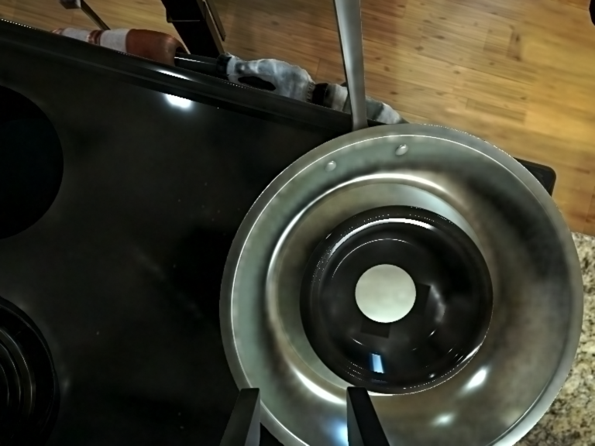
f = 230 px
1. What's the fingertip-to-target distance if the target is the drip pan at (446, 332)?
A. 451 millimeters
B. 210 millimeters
B.
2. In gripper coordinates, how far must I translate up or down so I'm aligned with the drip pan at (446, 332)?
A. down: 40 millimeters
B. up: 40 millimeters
A.
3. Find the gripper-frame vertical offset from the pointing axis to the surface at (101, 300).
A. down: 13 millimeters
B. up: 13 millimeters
A.
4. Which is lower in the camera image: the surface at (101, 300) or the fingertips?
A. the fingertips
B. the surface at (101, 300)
A.
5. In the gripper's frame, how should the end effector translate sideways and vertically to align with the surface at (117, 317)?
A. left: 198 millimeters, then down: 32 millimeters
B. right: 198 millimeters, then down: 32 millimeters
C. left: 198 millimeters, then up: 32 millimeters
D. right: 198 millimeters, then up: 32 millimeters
A.
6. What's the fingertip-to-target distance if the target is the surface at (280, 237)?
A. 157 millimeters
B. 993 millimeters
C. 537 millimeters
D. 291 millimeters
A.
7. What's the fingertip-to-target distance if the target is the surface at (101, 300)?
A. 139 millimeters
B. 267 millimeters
B.
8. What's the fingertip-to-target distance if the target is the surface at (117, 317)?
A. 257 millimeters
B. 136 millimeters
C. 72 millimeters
A.
